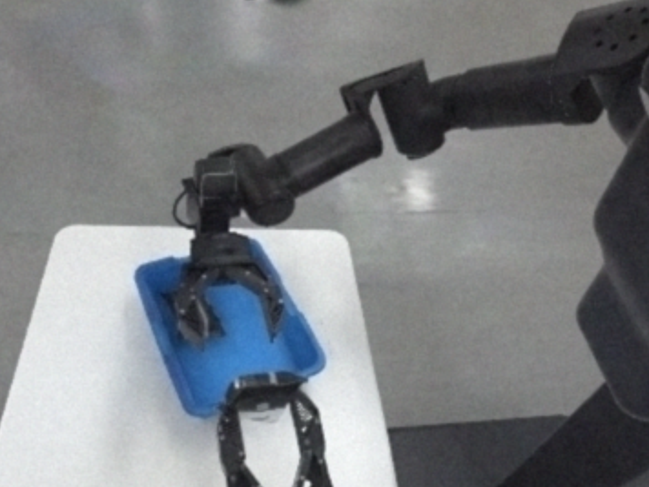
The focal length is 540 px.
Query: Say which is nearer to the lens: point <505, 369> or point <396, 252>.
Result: point <505, 369>
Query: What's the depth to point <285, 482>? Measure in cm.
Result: 78cm
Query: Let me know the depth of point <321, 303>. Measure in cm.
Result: 103cm
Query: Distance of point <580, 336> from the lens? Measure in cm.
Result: 204cm
